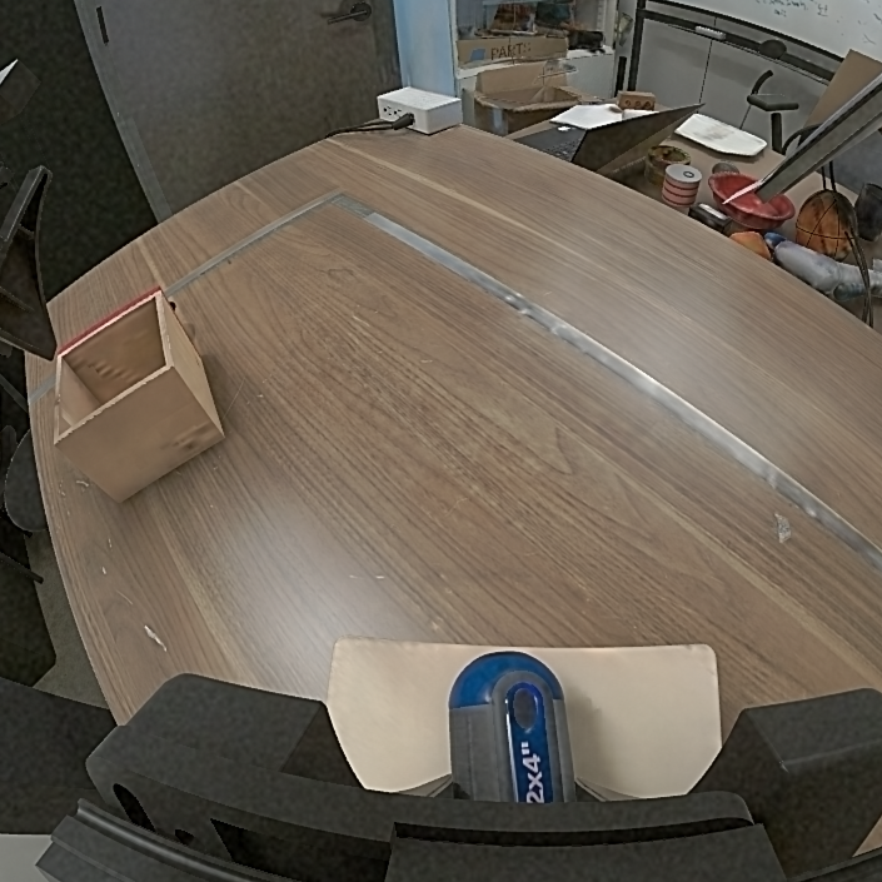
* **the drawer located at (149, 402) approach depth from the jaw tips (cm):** 18.6
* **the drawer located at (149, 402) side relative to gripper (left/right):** left
